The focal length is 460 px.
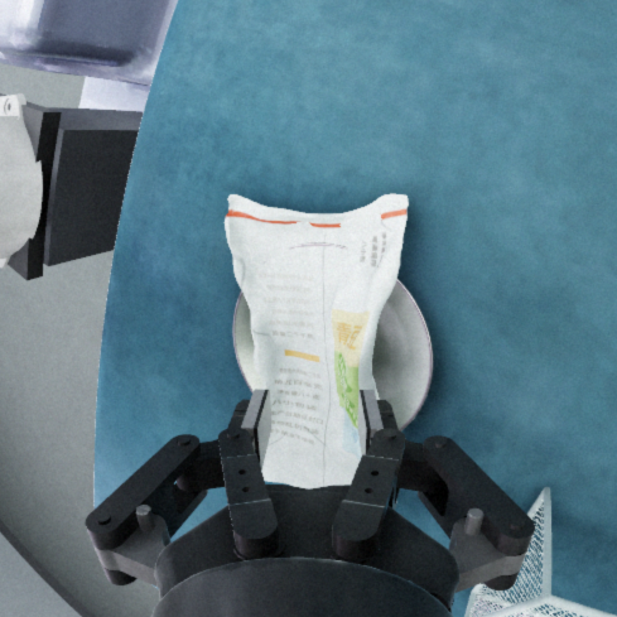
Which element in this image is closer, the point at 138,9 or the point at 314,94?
the point at 314,94

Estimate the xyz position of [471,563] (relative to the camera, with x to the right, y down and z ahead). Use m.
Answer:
(0.045, 0.072, 0.111)

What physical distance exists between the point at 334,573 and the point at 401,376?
20.4cm

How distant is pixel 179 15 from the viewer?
280 millimetres

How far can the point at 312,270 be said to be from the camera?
0.273 m

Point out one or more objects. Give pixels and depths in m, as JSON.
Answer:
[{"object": "white mesh holder", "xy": [583, 610], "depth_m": 0.160}]

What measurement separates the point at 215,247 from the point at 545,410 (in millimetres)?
239

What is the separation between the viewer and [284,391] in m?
0.307

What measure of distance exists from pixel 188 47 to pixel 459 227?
0.728ft

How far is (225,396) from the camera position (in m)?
0.350

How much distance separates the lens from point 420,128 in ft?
0.768

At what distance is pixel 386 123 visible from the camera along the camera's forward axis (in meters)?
0.242

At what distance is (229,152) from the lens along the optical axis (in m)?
0.291

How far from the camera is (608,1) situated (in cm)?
16.7

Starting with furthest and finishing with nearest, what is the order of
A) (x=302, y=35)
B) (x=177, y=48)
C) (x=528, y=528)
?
(x=177, y=48) > (x=302, y=35) > (x=528, y=528)

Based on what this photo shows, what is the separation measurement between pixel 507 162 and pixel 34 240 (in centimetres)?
41.9

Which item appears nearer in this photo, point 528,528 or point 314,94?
point 528,528

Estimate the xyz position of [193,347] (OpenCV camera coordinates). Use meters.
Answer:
(-0.089, 0.030, 0.351)
